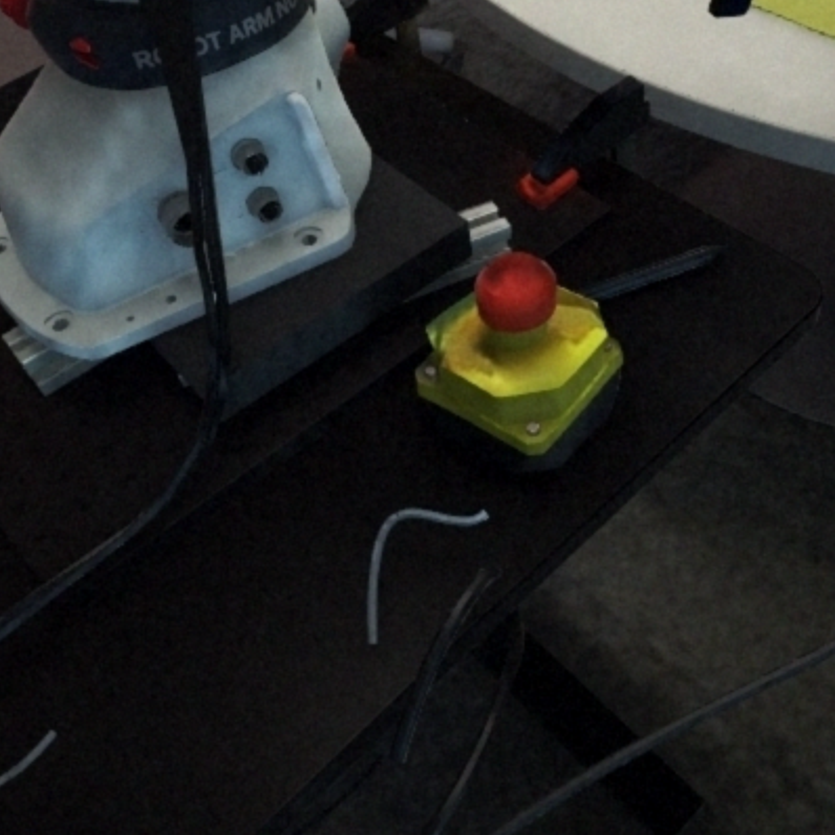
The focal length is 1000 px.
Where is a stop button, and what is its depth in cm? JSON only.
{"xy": [533, 372], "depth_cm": 45.6}
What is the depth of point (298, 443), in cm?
52.7
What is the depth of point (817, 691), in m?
1.192
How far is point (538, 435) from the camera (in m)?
0.470
